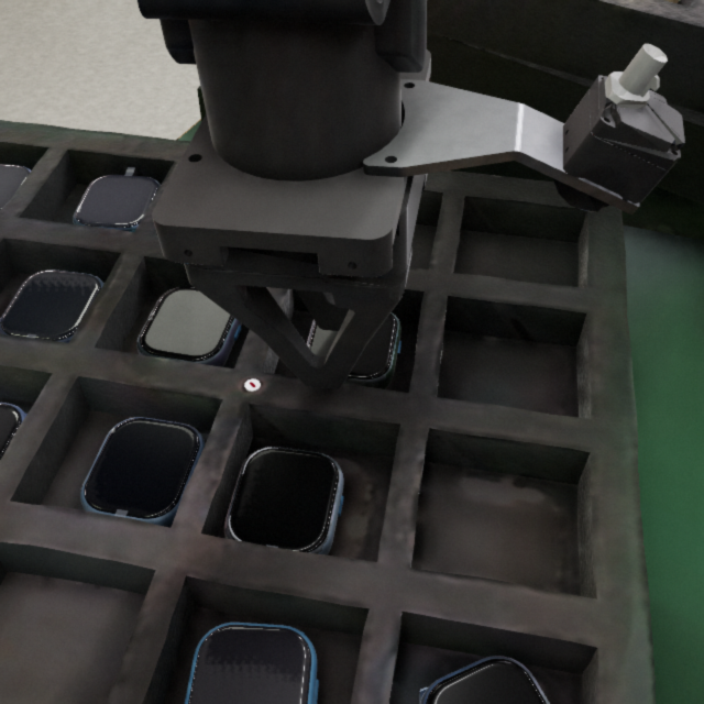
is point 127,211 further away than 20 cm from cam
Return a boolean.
True

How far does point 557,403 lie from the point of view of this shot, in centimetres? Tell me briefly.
Roughly 34.2 cm from the viewpoint.

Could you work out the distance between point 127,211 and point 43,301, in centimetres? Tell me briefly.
roughly 6.9 cm

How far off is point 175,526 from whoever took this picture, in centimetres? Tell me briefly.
The depth is 27.6 cm.

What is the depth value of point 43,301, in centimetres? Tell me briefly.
Roughly 35.9 cm from the viewpoint.

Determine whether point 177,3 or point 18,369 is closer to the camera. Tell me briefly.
Going with point 177,3.

